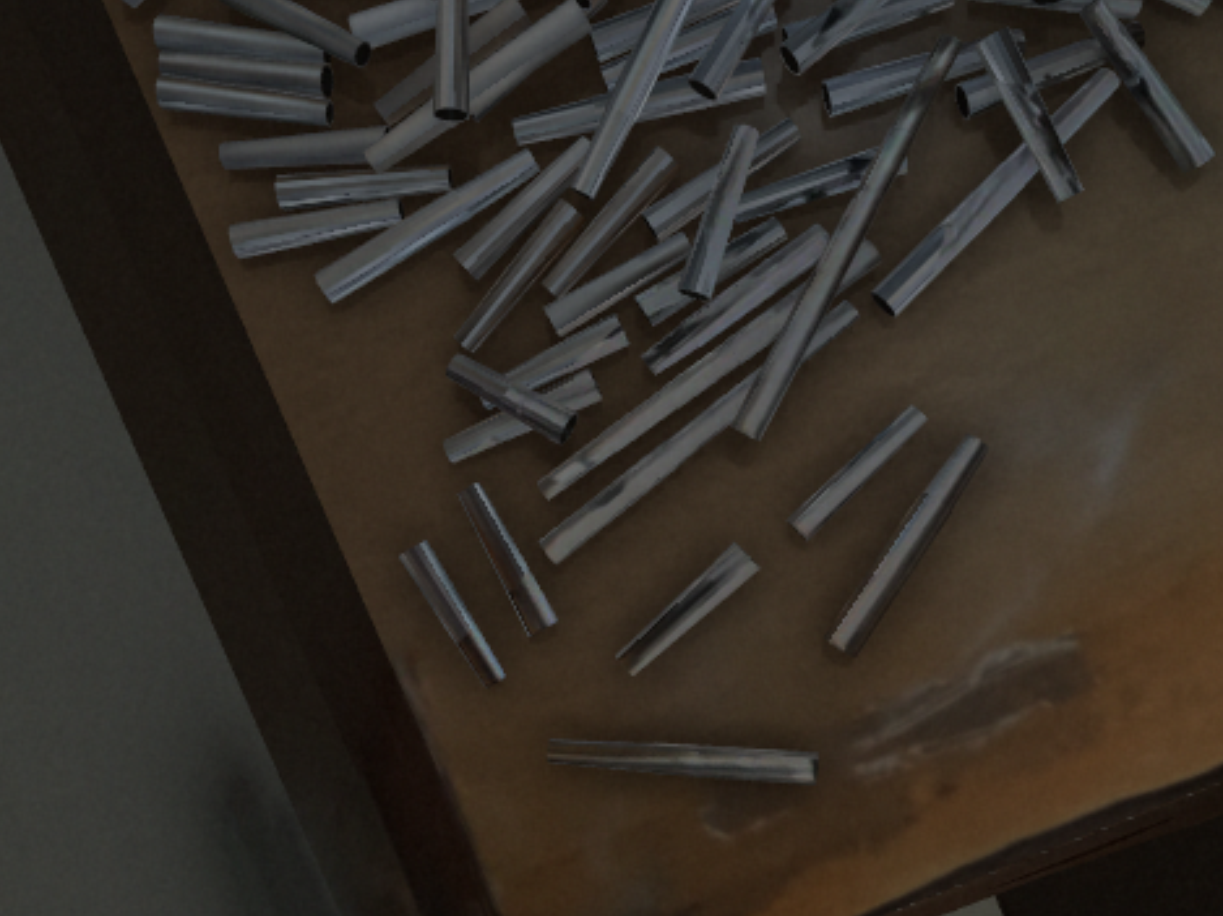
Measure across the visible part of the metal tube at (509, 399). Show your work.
True size ≈ 3.3 cm
Edges: (447, 368), (571, 430)
Size in pixels = √((571 − 447)² + (430 − 368)²) = 139 px
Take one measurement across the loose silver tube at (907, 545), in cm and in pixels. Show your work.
True size ≈ 5.9 cm
Edges: (838, 649), (979, 438)
Size in pixels = √((979 − 838)² + (649 − 438)²) = 254 px
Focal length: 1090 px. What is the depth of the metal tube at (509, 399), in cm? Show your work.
Depth = focal length × true size / size in pixels = 1090 × 3.3 / 139 = 25.9 cm
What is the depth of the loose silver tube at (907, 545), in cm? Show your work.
Depth = focal length × true size / size in pixels = 1090 × 5.9 / 254 = 25.3 cm
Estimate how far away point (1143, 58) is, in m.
0.24
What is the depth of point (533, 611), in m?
0.26
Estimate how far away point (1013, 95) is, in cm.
24.1
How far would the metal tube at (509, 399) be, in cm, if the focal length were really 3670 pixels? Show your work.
Depth = focal length × true size / size in pixels = 3670 × 3.3 / 139 = 87.1 cm
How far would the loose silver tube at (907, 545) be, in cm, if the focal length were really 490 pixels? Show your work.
Depth = focal length × true size / size in pixels = 490 × 5.9 / 254 = 11.4 cm
